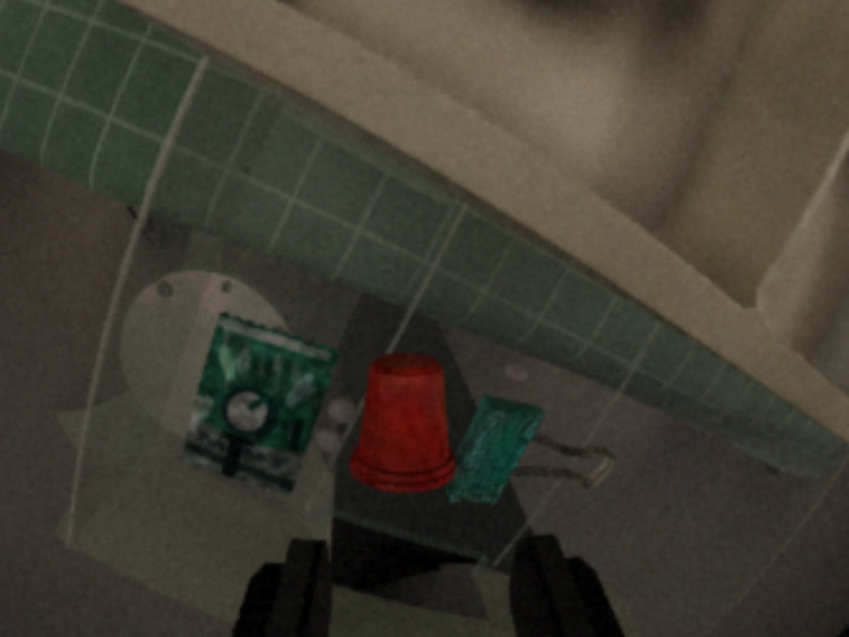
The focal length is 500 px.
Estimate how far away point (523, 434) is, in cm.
14.6
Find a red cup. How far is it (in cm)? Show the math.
Position in the image: (429, 462)
Endpoints: (402, 354), (402, 491)
Size in pixels = 491 - 354 = 137 px
Actual size: about 3.6 cm
Depth = focal length * actual size / size in pixels = 500 * 3.6 / 137 = 13.1 cm
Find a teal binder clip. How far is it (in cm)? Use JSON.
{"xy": [475, 457], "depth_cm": 14.3}
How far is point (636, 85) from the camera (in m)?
0.068
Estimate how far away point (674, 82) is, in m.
0.068
